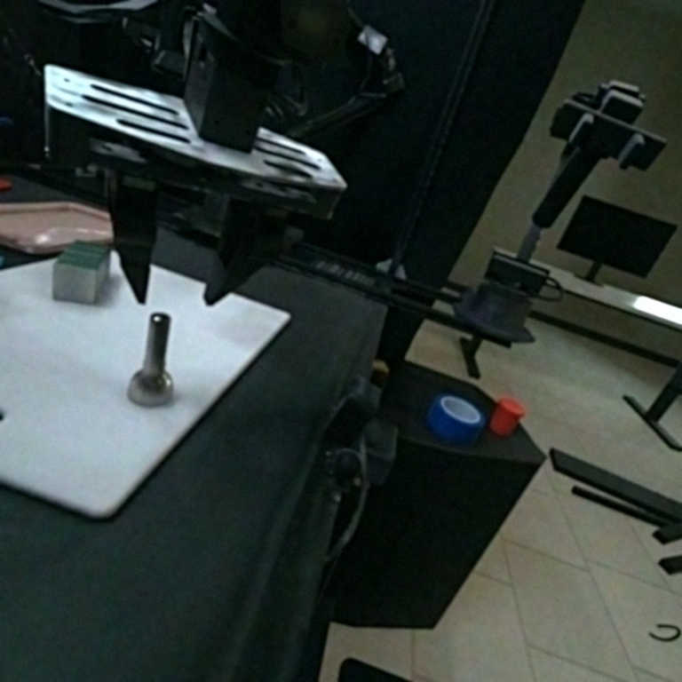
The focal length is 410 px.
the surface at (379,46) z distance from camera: 0.71 metres
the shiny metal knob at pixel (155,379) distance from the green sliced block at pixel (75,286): 0.18 metres
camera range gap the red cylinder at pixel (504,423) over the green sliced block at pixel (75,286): 0.45 metres
